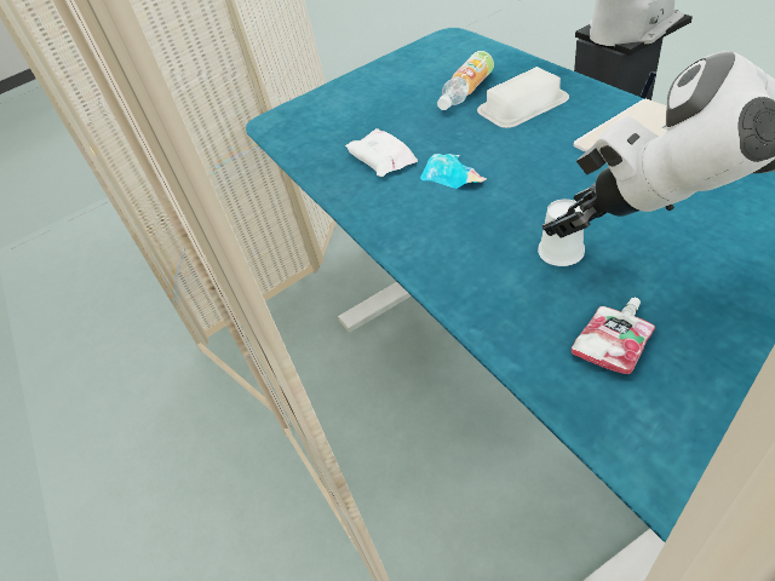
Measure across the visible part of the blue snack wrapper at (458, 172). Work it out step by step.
True size ≈ 12.9 cm
Endpoints: (427, 164), (485, 179)
Apparent size = √((485 − 427)² + (179 − 164)²) = 60 px
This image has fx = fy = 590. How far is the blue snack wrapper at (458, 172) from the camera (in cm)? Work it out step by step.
Depth = focal length × true size ÷ apparent size = 590 × 12.9 ÷ 60 = 126.8 cm
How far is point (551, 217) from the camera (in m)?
0.945
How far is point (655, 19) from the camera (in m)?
1.379
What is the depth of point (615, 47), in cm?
141.6
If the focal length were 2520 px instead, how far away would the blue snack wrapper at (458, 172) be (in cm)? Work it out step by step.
Depth = focal length × true size ÷ apparent size = 2520 × 12.9 ÷ 60 = 541.8 cm
